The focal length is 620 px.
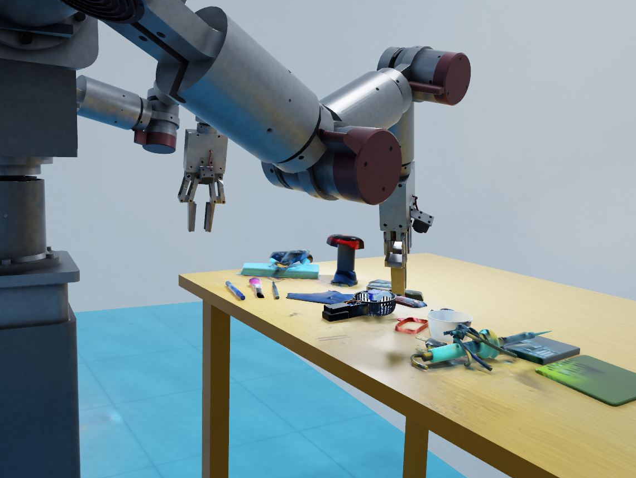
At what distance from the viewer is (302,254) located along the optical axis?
134.1cm

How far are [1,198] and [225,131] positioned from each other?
0.397 metres

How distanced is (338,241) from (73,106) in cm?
66.9

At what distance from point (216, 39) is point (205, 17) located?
41 mm

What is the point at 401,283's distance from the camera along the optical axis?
39.54 inches

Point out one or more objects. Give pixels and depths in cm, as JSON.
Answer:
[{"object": "flat green panel", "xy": [587, 375], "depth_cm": 79.7}, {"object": "black handheld fan", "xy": [335, 312], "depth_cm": 101.6}, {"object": "light blue box", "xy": [247, 269], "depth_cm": 133.7}, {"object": "soldering iron", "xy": [435, 354], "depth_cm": 81.3}]

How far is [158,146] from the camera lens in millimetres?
1376

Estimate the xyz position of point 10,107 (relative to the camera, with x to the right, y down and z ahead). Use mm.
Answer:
(-343, -147, 684)

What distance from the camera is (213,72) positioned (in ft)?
1.555

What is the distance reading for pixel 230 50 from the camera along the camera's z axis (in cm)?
47.7

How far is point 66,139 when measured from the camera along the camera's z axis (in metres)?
0.716

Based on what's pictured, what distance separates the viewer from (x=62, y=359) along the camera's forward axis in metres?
0.804

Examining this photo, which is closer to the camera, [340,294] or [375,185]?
[375,185]

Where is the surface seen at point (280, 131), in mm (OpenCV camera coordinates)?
(-33, -93, 539)

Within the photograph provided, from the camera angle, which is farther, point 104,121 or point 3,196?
point 104,121

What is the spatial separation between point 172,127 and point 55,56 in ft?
2.511

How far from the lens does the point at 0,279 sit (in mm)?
752

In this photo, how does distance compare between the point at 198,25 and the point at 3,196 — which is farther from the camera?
the point at 3,196
